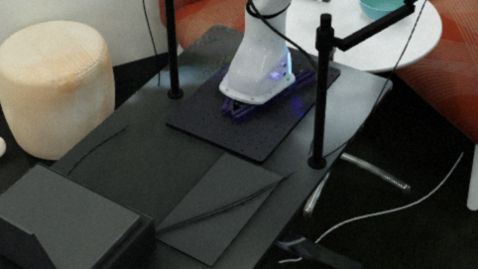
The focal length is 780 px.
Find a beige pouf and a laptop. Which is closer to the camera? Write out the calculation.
Beige pouf: at (55, 71), depth ≈ 297.7 cm
Laptop: at (73, 223), depth ≈ 169.4 cm
Compare the depths: 169.4 < 297.7
Closer to the camera: laptop
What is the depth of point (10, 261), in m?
1.641
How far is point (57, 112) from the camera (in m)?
3.002
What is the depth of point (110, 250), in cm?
163.3
